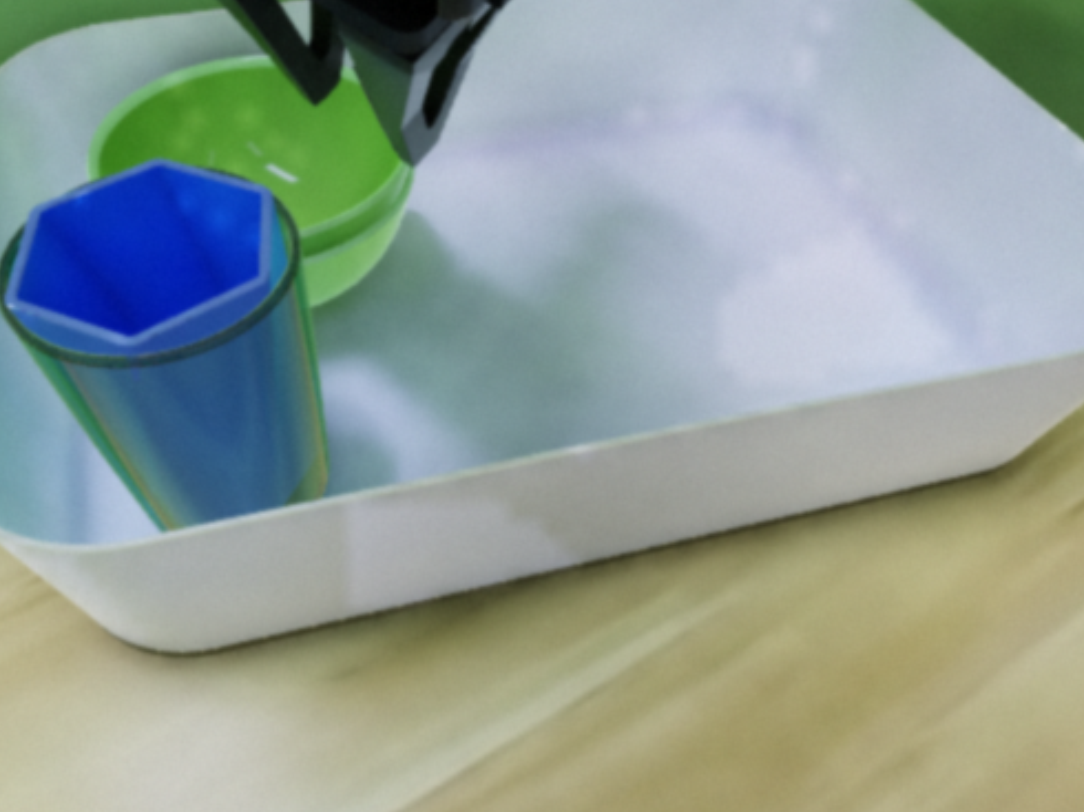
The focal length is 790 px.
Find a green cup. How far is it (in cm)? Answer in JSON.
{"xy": [251, 454], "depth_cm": 21.8}
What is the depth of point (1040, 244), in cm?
29.4
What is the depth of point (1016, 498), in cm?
28.5
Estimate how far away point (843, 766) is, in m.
0.231
